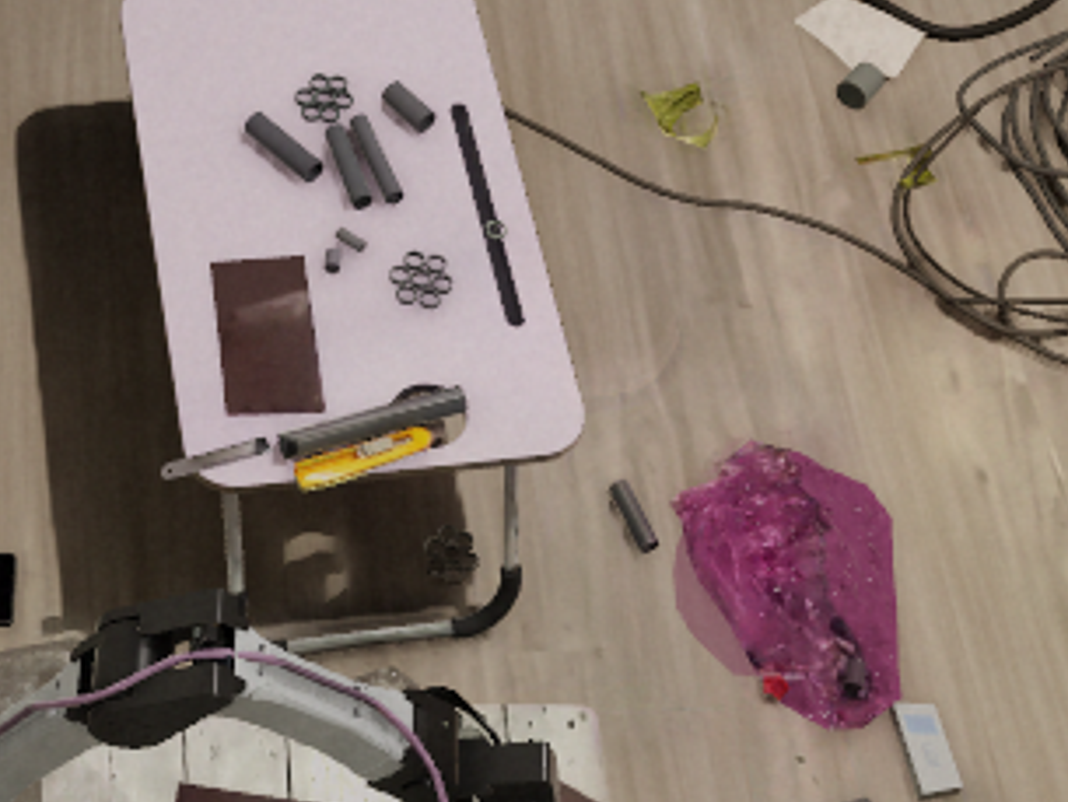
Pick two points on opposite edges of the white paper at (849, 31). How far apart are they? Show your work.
Actual size ≈ 14.9 cm
Edge pixels: (807, 10), (906, 60)
Size in the image = sqrt((906 - 807)^2 + (60 - 10)^2) = 111 px
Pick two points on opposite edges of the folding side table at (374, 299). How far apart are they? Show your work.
Actual size ≈ 42.2 cm
Edge pixels: (165, 330), (549, 274)
Size in the image = sqrt((549 - 165)^2 + (330 - 274)^2) = 388 px
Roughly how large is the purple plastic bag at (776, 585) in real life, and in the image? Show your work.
Actual size ≈ 24.3 cm
Edge pixels: (676, 592), (892, 579)
Size in the image = sqrt((892 - 676)^2 + (592 - 579)^2) = 216 px
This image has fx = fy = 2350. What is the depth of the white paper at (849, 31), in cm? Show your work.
Depth = focal length * actual size / size in the image = 2350 * 14.9 / 111 = 315.5 cm
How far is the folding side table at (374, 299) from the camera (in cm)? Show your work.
Depth = focal length * actual size / size in the image = 2350 * 42.2 / 388 = 255.6 cm
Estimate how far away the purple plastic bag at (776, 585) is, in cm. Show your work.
Depth = focal length * actual size / size in the image = 2350 * 24.3 / 216 = 264.4 cm
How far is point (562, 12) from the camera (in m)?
3.15
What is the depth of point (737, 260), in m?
2.90
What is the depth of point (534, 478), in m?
2.71
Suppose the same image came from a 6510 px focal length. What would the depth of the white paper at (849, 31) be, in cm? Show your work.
Depth = focal length * actual size / size in the image = 6510 * 14.9 / 111 = 873.9 cm
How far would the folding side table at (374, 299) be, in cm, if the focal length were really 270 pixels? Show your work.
Depth = focal length * actual size / size in the image = 270 * 42.2 / 388 = 29.4 cm
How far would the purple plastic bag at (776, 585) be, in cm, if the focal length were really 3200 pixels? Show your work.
Depth = focal length * actual size / size in the image = 3200 * 24.3 / 216 = 360.0 cm
